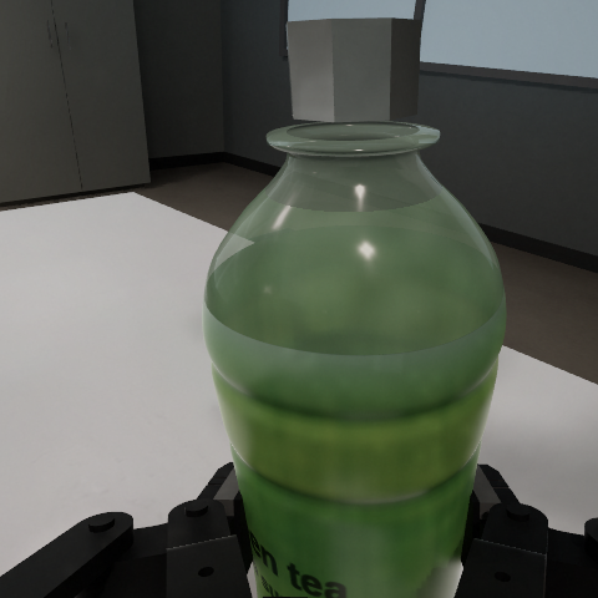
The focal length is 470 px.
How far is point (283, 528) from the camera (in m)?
0.101
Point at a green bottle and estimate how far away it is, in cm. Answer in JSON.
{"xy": [323, 349], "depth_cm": 7.5}
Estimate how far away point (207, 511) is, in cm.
10.4
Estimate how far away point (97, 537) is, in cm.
9.4
